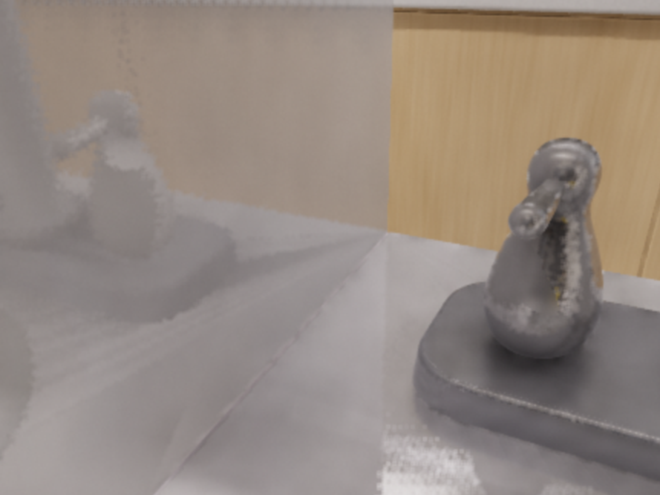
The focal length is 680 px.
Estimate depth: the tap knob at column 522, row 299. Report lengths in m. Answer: 0.165
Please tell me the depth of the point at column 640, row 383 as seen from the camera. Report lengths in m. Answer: 0.167
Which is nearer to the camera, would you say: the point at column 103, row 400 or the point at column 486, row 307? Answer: point at column 103, row 400
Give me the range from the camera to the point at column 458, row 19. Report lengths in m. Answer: 0.681
